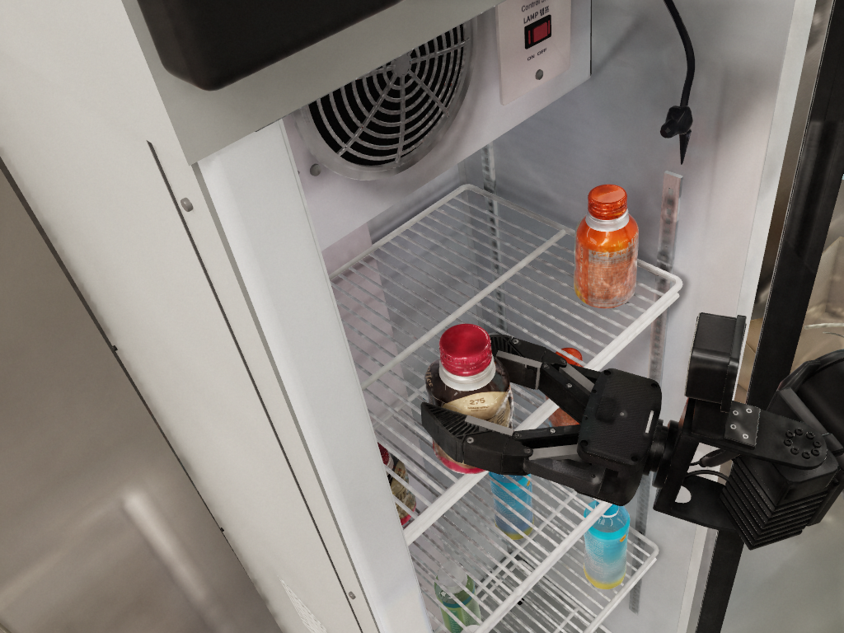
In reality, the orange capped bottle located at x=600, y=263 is 2.5 inches wide.
